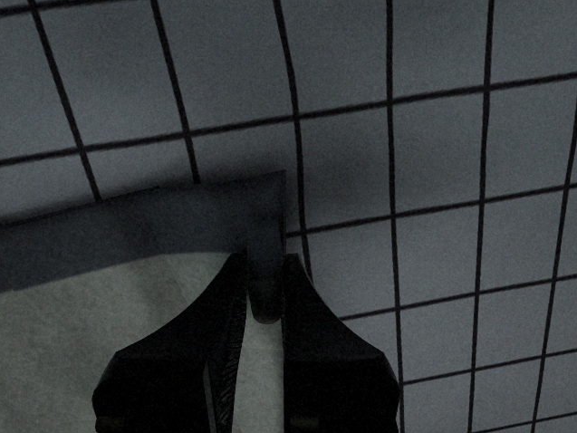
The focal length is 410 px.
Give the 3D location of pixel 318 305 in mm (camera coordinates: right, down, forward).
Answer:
(8, 25, 117)

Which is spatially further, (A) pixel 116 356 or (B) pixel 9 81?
(B) pixel 9 81

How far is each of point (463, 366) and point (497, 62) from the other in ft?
0.498

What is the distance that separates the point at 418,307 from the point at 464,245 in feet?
0.121

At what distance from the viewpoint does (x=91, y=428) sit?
0.199 metres

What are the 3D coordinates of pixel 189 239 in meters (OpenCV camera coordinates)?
(-0.039, 0.009, 0.161)

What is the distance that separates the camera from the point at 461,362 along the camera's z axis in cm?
21.7

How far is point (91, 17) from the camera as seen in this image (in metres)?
0.139

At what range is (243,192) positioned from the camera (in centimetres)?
14.4

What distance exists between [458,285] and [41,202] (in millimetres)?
187

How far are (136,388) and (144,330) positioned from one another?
0.105 metres

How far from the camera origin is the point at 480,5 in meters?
0.152

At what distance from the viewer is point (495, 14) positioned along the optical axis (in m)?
0.154

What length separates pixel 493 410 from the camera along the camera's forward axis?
0.766 ft

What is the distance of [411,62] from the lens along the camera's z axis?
0.514 ft

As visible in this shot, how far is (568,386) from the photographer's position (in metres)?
0.233

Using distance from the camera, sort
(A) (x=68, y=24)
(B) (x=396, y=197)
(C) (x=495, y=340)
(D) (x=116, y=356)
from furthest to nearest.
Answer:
(C) (x=495, y=340) > (B) (x=396, y=197) > (A) (x=68, y=24) > (D) (x=116, y=356)

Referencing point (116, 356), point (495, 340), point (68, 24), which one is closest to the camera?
point (116, 356)

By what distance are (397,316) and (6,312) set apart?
173 mm

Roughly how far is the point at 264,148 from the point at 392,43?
0.204 ft

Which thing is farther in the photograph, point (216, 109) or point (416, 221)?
point (416, 221)

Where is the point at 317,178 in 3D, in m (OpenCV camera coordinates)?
(0.012, -0.016, 0.170)

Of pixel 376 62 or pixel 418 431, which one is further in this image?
pixel 418 431
